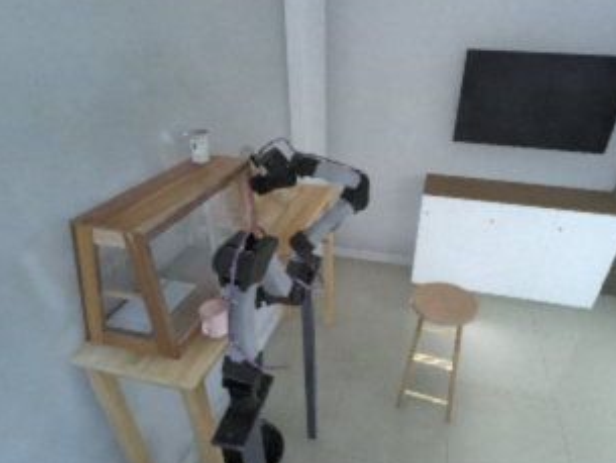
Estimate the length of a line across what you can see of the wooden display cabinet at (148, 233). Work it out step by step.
Actual size ≈ 55.5 cm
Opposite edges: (113, 345), (170, 168)
Apparent size = √((170 − 113)² + (345 − 168)²) = 186 px
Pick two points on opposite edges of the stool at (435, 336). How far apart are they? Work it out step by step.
Actual size ≈ 64.5 cm
Opposite edges: (420, 398), (450, 283)
Apparent size = √((450 − 420)² + (398 − 283)²) = 119 px
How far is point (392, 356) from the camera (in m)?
2.51
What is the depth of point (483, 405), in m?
2.22
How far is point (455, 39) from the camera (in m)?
2.51
